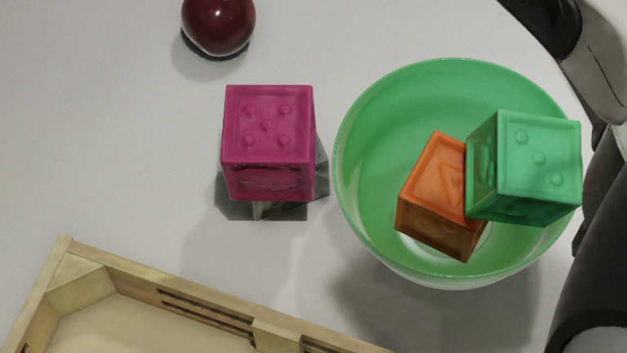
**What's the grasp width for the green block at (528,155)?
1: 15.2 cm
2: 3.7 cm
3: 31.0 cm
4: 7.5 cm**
4

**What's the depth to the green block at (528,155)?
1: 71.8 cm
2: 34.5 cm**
1

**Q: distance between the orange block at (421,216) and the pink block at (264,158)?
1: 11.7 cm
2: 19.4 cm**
1

